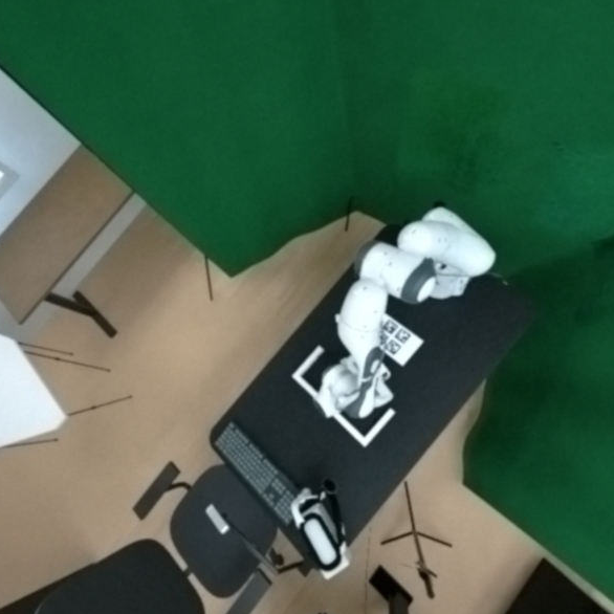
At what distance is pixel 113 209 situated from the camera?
198.5cm

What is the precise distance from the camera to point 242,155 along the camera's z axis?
164.2 cm

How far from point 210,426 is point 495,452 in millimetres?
1650

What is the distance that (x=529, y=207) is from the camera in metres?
1.449

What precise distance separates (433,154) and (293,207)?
911mm

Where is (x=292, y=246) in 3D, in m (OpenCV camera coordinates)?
(-0.124, -0.439, 2.462)

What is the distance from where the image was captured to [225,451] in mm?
1324

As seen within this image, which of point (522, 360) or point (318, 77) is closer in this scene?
point (318, 77)

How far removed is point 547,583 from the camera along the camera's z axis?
1449 millimetres

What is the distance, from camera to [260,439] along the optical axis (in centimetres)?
132.8

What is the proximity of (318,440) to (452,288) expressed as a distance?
791 mm

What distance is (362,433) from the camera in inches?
49.45

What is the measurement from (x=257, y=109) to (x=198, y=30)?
1.235 ft

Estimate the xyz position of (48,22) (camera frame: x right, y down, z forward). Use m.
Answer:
(-0.790, -0.857, 0.964)

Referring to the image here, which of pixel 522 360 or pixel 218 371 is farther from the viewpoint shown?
pixel 218 371

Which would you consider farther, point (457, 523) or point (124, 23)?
point (457, 523)

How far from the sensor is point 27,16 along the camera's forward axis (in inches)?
36.76
